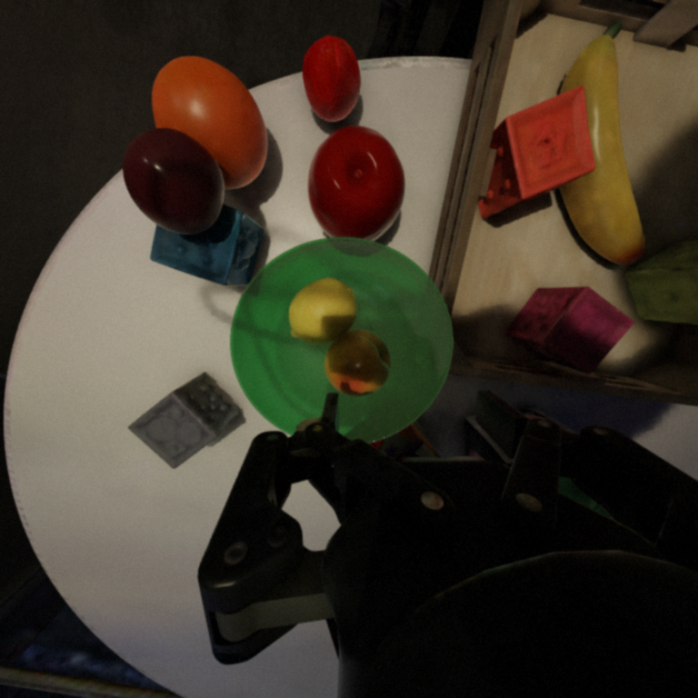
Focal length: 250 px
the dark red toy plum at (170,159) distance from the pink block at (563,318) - 28cm
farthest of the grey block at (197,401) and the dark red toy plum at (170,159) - the grey block
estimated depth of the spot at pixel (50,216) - 116cm
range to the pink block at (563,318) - 20cm
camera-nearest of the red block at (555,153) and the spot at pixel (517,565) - the spot at pixel (517,565)
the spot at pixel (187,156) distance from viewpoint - 14cm
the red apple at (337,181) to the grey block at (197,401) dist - 21cm
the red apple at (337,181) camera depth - 16cm
